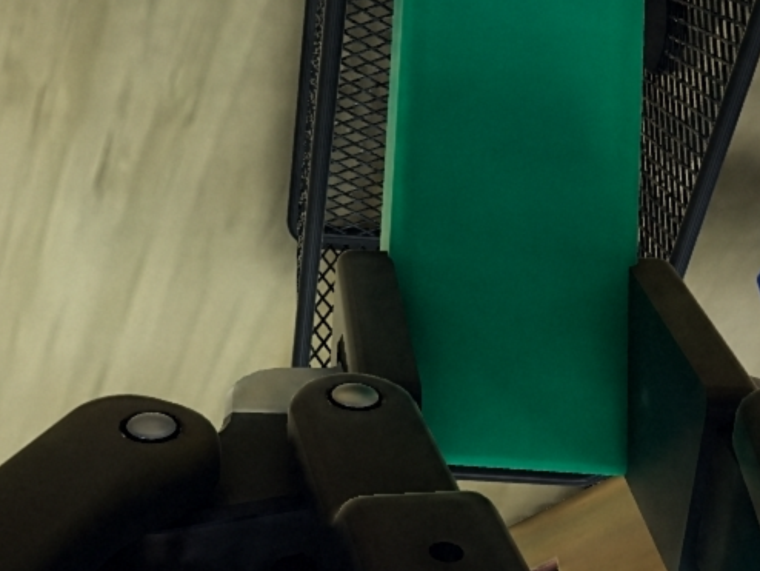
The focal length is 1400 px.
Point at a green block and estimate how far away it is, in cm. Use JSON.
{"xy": [540, 85], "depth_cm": 16.8}
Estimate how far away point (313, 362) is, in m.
0.32
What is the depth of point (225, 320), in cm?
31.5
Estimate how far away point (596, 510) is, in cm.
34.3
